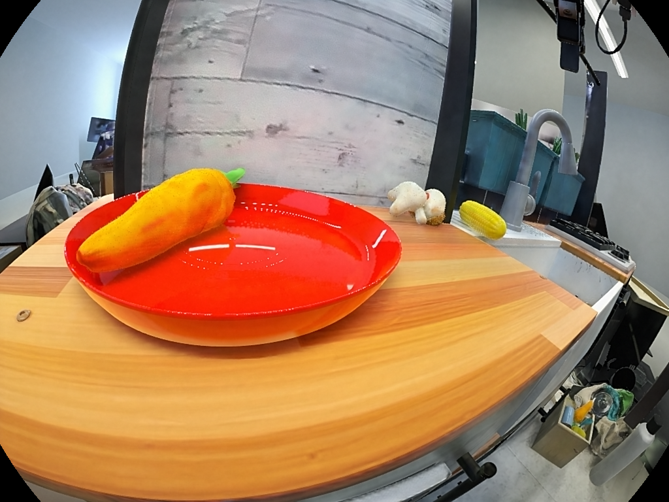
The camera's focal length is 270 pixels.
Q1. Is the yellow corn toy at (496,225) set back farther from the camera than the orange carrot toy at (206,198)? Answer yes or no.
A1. Yes.

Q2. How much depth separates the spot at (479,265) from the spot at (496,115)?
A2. 11.8 cm.

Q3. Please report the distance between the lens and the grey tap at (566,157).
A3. 30.3 cm.

